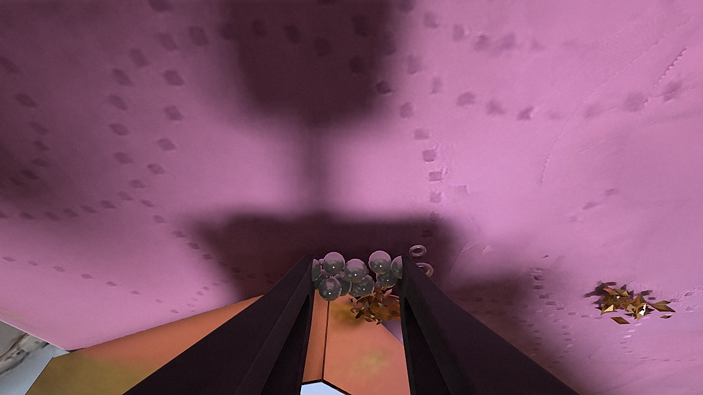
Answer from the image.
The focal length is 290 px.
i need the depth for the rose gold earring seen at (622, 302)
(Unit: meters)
Depth: 0.126 meters.
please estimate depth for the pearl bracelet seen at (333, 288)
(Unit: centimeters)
Its depth is about 10.1 centimeters.
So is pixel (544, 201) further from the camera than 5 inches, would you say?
No
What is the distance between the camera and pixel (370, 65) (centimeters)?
6.9 centimeters, roughly.
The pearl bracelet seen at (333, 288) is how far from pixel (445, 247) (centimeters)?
Approximately 4.7 centimeters.
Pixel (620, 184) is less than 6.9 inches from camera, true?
Yes
